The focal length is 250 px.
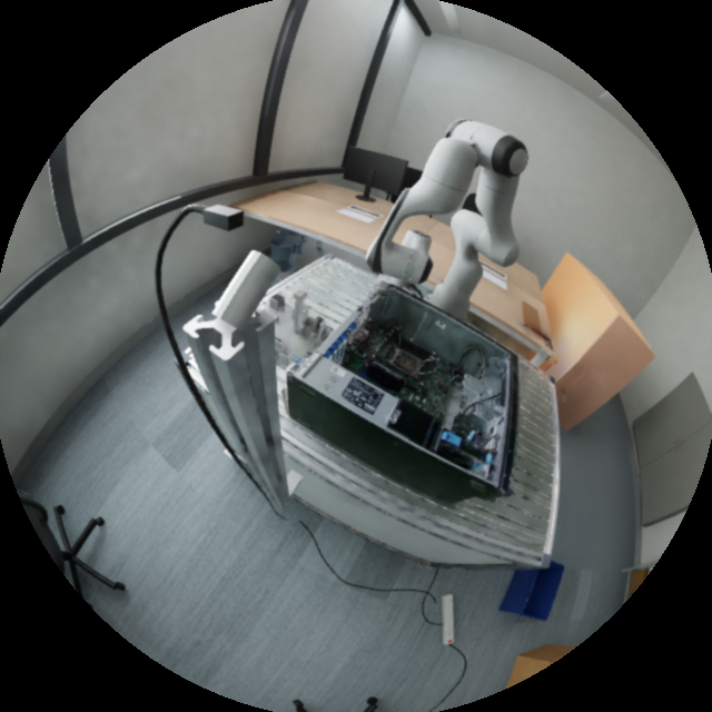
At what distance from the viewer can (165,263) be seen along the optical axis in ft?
4.36

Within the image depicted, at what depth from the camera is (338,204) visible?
1.82 metres

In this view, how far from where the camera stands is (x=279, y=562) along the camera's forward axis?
0.87m

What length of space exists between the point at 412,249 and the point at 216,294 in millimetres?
1858

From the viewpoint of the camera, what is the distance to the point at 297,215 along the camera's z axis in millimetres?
1532

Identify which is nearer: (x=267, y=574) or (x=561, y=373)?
(x=267, y=574)

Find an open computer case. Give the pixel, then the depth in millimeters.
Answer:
(385, 427), 398 millimeters

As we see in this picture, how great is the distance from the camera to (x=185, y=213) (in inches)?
4.12

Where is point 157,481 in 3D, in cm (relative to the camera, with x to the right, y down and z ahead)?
(-105.0, 66.2, 92.2)

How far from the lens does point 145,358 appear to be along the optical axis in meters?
1.33

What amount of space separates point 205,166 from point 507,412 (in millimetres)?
2061

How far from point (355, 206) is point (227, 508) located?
226.5 cm

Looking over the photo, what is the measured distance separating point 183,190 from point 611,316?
307.3cm

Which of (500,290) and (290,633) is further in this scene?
(500,290)

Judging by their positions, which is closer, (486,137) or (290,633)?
(486,137)

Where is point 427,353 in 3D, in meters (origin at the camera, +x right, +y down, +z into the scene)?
(0.220, -0.009, 0.752)

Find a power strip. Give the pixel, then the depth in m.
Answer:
(446, 609), 0.784 m

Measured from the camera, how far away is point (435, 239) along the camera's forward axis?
5.529ft

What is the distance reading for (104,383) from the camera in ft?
3.63
